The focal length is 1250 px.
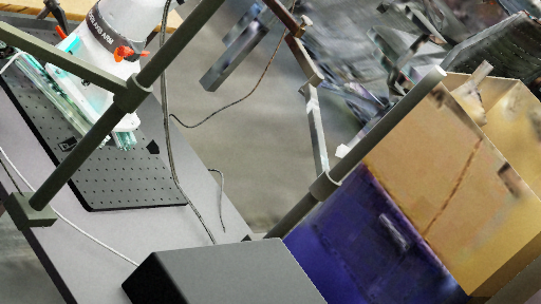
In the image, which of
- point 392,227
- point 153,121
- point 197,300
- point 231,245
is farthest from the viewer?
point 392,227

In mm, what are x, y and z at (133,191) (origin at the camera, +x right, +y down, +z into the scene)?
(-254, 73, 2314)

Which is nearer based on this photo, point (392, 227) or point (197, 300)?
point (197, 300)

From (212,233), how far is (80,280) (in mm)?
443

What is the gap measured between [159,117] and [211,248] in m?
0.507

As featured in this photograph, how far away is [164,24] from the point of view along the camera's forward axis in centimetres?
227.5

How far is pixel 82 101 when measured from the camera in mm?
2318

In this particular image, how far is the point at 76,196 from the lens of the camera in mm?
2195

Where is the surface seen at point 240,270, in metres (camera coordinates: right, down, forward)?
(-0.053, 0.210, 2.203)

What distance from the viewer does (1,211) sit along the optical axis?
3.318 meters

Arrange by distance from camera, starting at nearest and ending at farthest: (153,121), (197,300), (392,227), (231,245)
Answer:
(197,300) → (231,245) → (153,121) → (392,227)

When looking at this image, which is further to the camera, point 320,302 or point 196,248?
point 320,302

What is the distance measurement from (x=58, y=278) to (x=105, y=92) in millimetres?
434

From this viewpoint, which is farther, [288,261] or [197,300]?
[288,261]

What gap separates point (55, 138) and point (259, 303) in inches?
18.78

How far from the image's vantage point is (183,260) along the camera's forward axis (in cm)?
210.0

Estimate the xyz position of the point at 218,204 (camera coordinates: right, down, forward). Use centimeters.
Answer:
(-10.6, 10.6, 252.5)

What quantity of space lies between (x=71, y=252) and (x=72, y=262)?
0.073ft

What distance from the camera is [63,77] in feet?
7.659

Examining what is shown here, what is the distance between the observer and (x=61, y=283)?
78.84 inches

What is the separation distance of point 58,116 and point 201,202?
0.346m

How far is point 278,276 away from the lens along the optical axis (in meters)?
2.281

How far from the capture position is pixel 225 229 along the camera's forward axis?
8.113 feet
